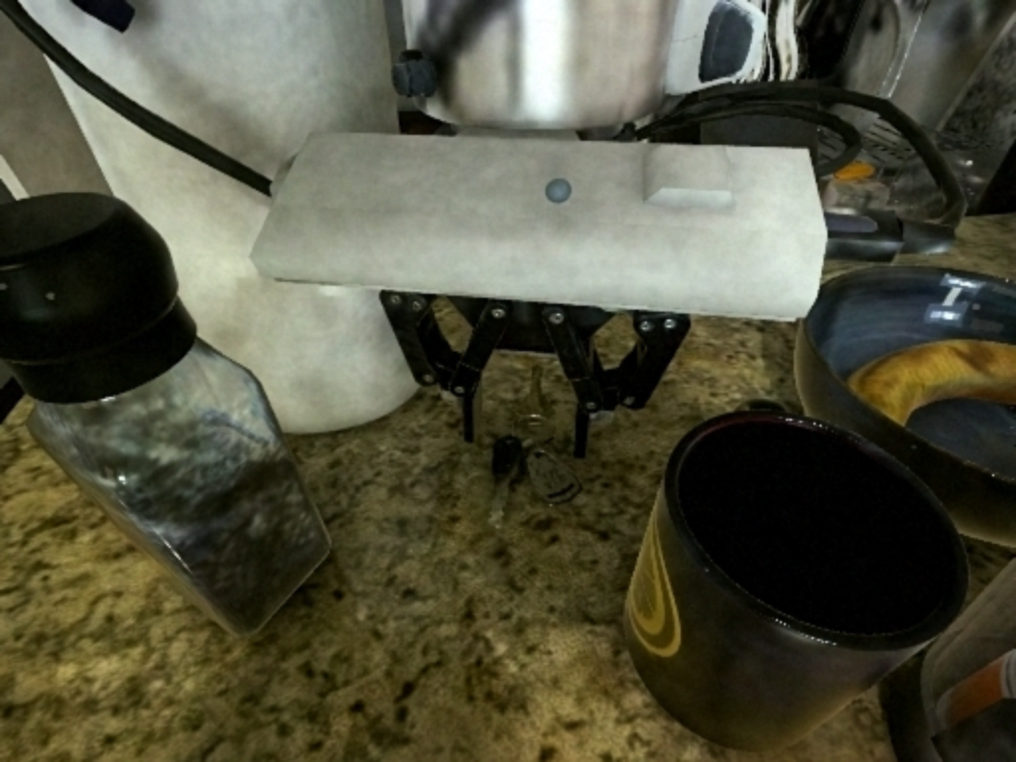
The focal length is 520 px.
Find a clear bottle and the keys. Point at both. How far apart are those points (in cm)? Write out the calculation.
Clear bottle: pixel (239, 526), depth ~ 19.3 cm
Keys: pixel (540, 465), depth ~ 28.9 cm
Difference in the image plane ~ 11.9 cm
Depth difference = 28.9 - 19.3 = 9.6 cm
Distance = sqrt(difference in the image plane**2 + depth difference**2) = sqrt(11.9**2 + 9.6**2) = 15.3 cm
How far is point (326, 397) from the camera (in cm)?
29.5
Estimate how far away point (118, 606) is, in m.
0.235
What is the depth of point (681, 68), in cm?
16.6
